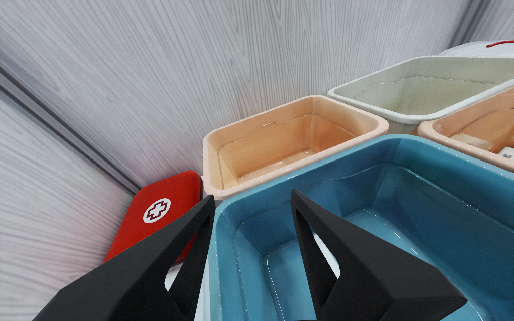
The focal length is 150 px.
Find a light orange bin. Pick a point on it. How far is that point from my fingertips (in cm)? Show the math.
Where the fingertips would meet: at (252, 198), depth ≈ 11.4 cm
Light orange bin: at (290, 132), depth ≈ 43.8 cm
Ahead = object depth - fingertip depth = 43.8 - 11.4 = 32.4 cm
Right of the fingertips ≈ 10.1 cm
Down from the fingertips ≈ -11.1 cm
Total distance = √(ahead² + right² + down²) = √(32.4² + 10.1² + (-11.1)²) = 35.7 cm
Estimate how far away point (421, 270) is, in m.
0.040
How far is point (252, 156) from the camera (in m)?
0.447
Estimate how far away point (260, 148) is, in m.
0.439
